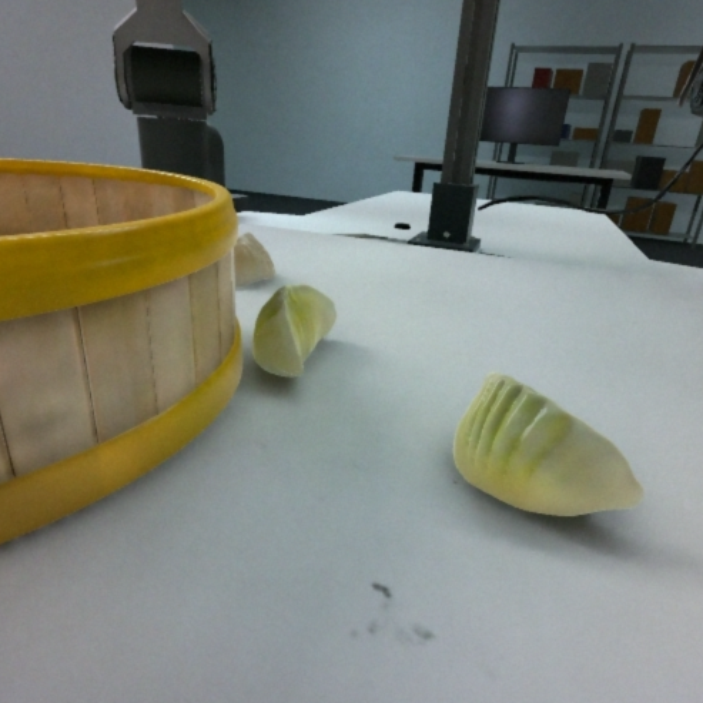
quick check: the spot at (461, 457) or the spot at (46, 194) closer to cam? Format: JSON -> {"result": "spot at (461, 457)"}
Farther one, the spot at (130, 244) or the spot at (244, 635)? Format: JSON -> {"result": "spot at (130, 244)"}
What distance separates the spot at (522, 546) from the camera (cm)? Format: JSON -> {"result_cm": 12.1}
Using depth, how far is the spot at (522, 546) from the spot at (46, 194) (cm)? Format: JSON -> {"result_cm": 27.3}
Camera distance of the spot at (149, 338) (cm)? Format: JSON -> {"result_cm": 12.8}
The spot at (364, 576): less than 19 cm from camera? Format: JSON -> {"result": true}
Judging from the image, how far is the spot at (149, 338) from the spot at (364, 576) (cm)? Format: JSON -> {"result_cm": 7.8}
In the actual world, the spot at (130, 244) is how far from the spot at (461, 457) (cm)? Format: JSON -> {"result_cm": 10.3}
